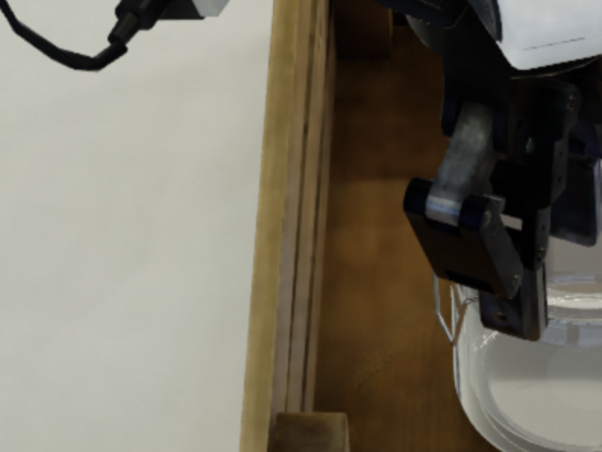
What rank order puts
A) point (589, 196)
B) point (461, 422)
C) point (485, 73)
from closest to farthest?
point (485, 73), point (589, 196), point (461, 422)

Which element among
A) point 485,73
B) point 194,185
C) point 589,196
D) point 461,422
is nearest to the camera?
point 485,73

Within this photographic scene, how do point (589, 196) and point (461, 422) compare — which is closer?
point (589, 196)

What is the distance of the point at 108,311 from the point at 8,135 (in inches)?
4.08

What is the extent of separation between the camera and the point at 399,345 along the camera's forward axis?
1232mm

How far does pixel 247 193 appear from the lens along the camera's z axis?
129.9cm

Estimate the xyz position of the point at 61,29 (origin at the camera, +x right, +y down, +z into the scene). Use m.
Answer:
(-0.095, -0.078, 1.369)

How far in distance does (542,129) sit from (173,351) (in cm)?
24.5

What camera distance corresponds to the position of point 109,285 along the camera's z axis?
4.163 feet

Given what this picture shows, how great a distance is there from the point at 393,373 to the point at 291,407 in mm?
99

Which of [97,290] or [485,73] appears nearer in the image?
[485,73]

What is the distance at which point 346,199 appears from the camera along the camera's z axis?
128.4 cm

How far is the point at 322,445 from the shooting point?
103.2cm

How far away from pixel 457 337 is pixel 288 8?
124mm

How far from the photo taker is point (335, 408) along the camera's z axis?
3.977 feet

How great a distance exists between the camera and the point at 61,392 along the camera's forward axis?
1234 mm

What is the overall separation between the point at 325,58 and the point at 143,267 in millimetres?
104

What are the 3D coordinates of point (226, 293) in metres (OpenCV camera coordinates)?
(-0.027, 0.025, 1.263)

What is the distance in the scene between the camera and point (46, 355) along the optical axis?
4.089 feet

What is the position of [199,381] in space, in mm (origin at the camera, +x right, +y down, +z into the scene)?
(-36, 56, 1234)

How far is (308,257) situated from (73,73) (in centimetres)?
18.8

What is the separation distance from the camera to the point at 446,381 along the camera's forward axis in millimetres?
1218

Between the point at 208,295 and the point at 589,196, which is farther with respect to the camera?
the point at 208,295
